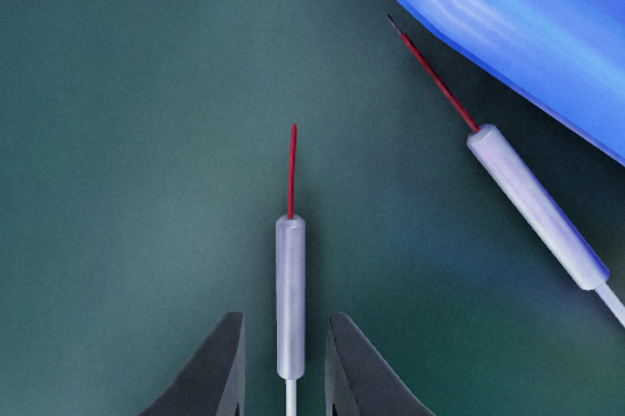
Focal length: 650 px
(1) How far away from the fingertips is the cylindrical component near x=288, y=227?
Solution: 1.0 inches.
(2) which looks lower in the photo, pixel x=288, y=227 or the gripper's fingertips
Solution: The gripper's fingertips.
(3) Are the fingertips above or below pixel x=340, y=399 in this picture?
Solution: Above.
